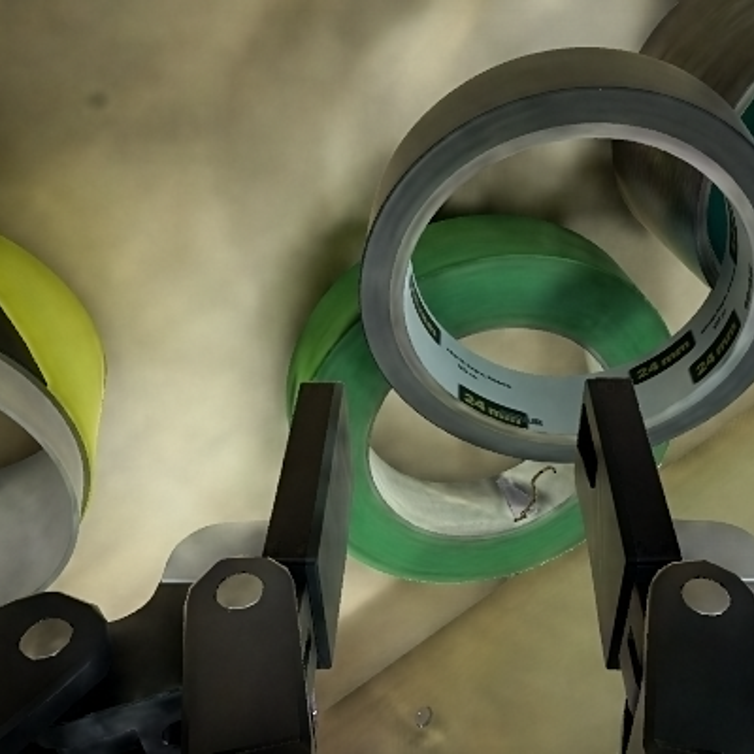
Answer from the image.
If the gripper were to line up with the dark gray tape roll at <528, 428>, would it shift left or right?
right
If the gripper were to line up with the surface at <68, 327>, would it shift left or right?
left
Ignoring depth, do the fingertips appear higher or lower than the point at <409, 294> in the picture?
lower
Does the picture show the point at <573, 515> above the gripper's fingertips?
no
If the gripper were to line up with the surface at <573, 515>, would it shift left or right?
right
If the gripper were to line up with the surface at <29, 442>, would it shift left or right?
left
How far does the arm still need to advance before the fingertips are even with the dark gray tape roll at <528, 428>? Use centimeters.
5 centimeters
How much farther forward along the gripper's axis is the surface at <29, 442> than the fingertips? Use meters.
0.08 meters
